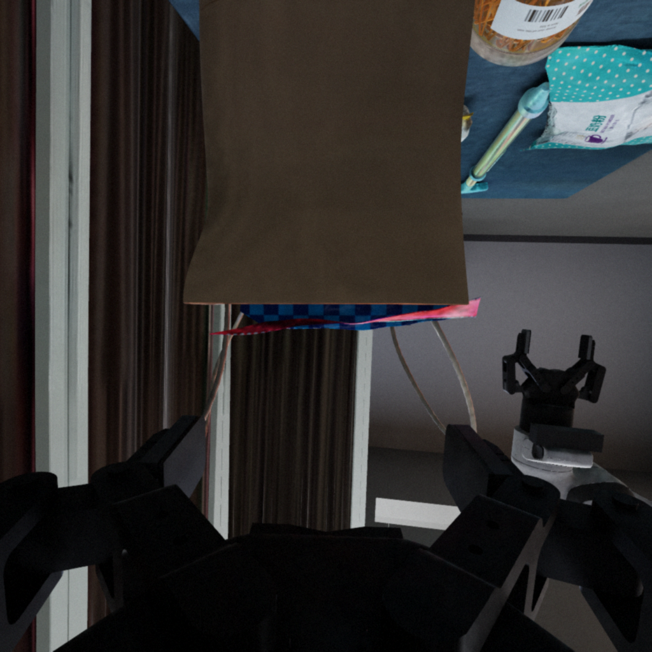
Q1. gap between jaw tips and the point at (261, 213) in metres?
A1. around 0.090 m

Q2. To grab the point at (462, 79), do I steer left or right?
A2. right

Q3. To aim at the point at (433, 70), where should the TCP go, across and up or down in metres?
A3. 0.041 m to the right; 0.137 m up

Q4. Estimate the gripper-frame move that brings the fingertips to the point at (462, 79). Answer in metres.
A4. 0.052 m to the right; 0.133 m up; 0.024 m forward

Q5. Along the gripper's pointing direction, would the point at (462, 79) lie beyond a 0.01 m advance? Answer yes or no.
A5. yes

